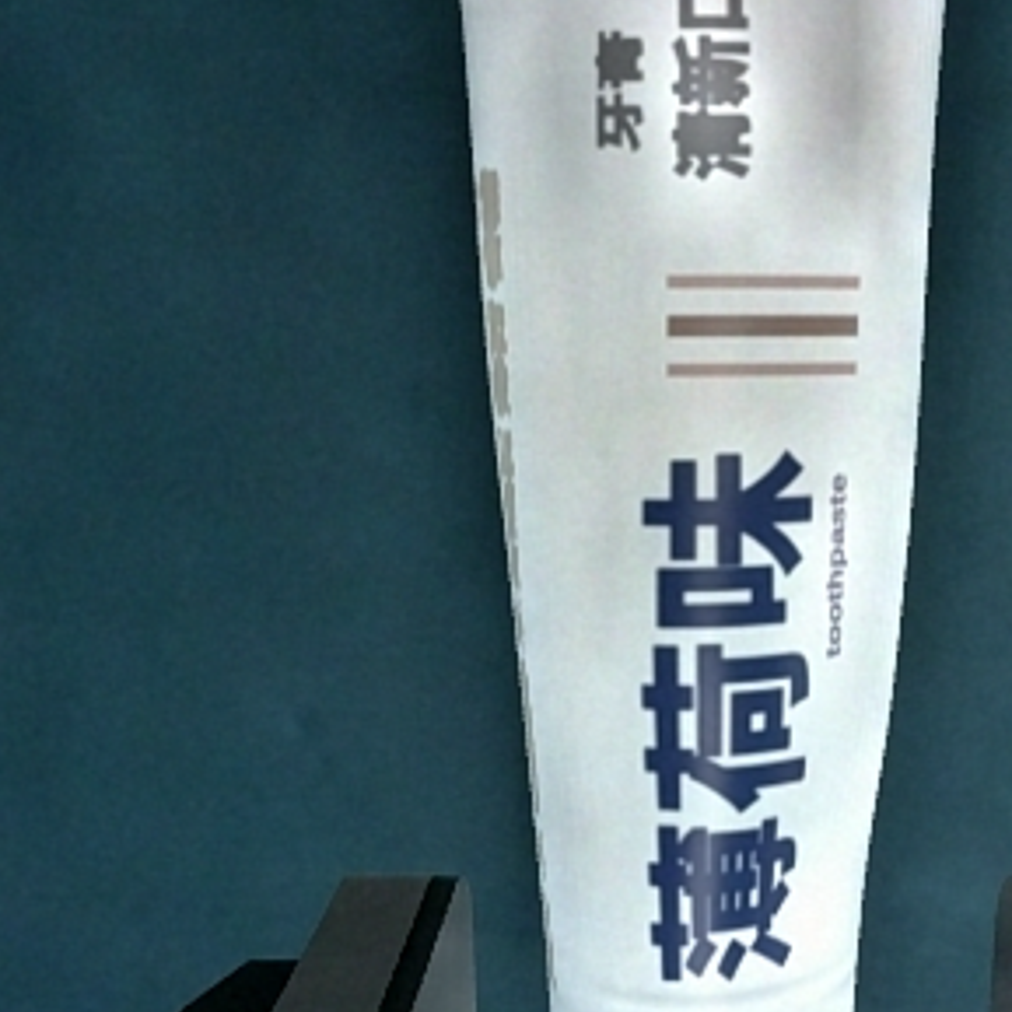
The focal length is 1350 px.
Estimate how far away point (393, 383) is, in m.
0.154
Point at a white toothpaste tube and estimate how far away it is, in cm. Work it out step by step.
Pixel: (747, 218)
Opposite edges: (505, 507), (910, 507)
Size in pixels = 910 - 505 = 405 px
Real size ≈ 4.1 cm
Depth = focal length * real size / size in pixels = 1350 * 4.1 / 405 = 13.7 cm
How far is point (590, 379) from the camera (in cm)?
13.0
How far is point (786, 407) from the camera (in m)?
0.130
